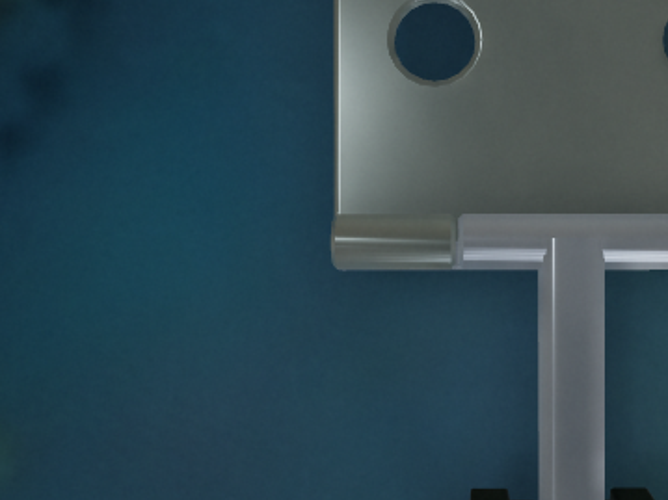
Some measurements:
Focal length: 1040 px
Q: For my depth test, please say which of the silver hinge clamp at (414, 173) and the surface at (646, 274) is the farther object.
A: It would be the surface at (646, 274).
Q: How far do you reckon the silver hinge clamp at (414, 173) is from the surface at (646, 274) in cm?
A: I'd say 4.8 cm.
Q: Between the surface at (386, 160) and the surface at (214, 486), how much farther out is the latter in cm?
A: The surface at (214, 486) is farther by 3.5 cm.
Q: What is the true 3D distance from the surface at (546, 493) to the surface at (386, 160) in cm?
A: Around 4.2 cm.
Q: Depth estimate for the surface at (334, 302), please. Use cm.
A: 15.3 cm or so.
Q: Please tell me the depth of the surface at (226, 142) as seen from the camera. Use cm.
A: Looks like 15.3 cm.
